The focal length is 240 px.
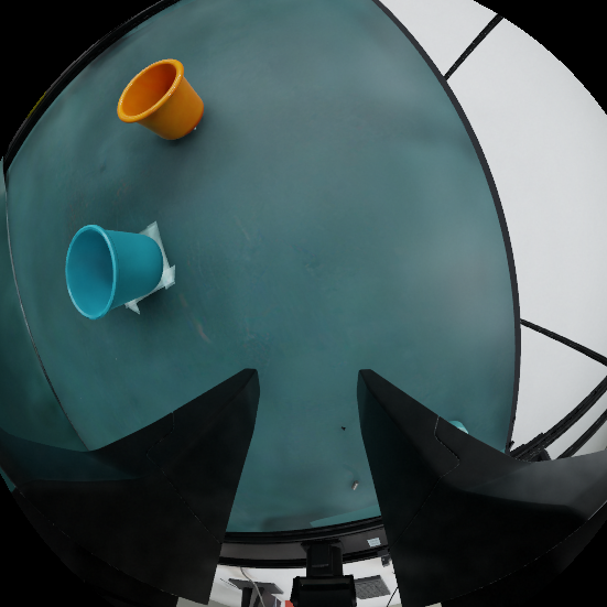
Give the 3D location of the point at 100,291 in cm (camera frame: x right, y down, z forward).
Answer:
(-17.7, -1.3, 16.1)

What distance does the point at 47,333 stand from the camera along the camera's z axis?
0.220m

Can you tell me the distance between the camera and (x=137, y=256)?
0.497 feet

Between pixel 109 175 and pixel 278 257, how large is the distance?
212mm

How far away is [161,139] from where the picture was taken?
168 millimetres

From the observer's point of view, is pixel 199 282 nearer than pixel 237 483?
No

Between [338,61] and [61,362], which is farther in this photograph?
[61,362]

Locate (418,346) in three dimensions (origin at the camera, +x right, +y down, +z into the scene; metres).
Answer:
(0.101, 0.037, 0.196)

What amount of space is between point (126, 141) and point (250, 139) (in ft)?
0.479

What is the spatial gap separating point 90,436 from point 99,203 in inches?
14.40

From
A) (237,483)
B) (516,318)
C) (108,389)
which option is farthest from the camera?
(108,389)

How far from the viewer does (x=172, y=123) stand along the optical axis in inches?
5.37

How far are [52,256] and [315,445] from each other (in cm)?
40.9

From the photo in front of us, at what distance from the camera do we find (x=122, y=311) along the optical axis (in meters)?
0.204

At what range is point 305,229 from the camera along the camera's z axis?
0.596ft

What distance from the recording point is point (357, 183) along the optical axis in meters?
0.172

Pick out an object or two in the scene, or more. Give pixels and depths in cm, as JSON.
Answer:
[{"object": "blue cup", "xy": [115, 260], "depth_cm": 12.3}, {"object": "dark grey rectangular panel", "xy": [372, 583], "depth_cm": 34.3}, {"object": "orange cup", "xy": [161, 89], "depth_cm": 12.7}]

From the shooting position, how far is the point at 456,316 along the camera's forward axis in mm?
188
